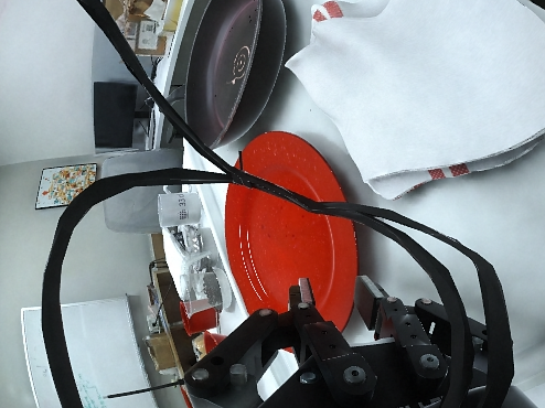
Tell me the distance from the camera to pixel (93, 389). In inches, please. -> around 38.3 inches
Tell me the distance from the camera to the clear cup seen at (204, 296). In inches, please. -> around 16.8 inches
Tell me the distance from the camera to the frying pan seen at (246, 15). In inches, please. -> around 13.2 inches
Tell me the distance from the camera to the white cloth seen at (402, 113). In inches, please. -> around 5.4 inches
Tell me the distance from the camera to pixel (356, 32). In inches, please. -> around 5.2 inches
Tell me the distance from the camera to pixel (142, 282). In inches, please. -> around 63.2 inches
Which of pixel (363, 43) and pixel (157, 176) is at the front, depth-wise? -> pixel (157, 176)
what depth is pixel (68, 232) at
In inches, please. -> around 2.2 inches
